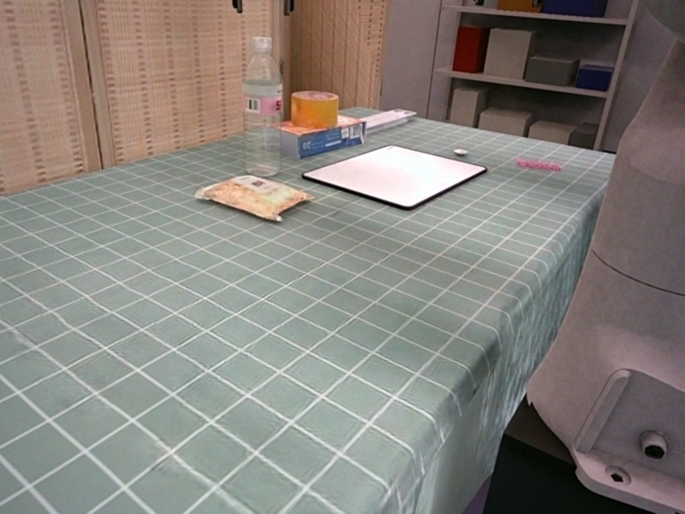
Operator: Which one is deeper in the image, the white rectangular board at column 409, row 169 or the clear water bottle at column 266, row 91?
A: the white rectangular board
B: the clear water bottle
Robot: A
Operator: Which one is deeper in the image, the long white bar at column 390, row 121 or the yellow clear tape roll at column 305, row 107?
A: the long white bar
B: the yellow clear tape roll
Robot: A
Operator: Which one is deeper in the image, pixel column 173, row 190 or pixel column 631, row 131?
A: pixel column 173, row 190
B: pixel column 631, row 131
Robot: A
